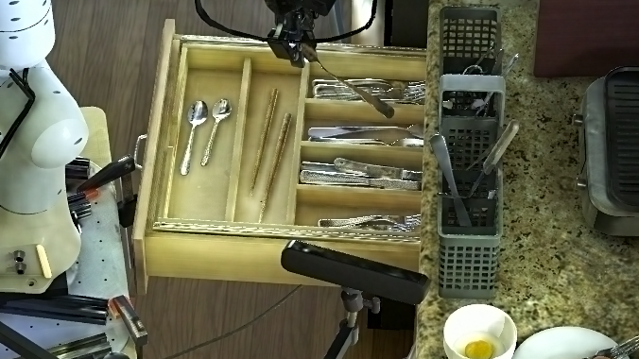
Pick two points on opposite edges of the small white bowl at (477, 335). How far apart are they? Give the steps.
Physical span ≈ 11.1 cm
Edge pixels: (444, 346), (514, 324)
Apparent span = √((514 − 444)² + (346 − 324)²) = 73 px
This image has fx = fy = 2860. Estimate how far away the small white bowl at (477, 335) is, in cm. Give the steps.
Depth = focal length × physical span / apparent span = 2860 × 11.1 / 73 = 434.9 cm
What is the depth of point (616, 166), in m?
4.339
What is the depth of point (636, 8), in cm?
447.8
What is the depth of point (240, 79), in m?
4.732
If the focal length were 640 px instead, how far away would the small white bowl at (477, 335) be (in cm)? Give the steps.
Depth = focal length × physical span / apparent span = 640 × 11.1 / 73 = 97.3 cm
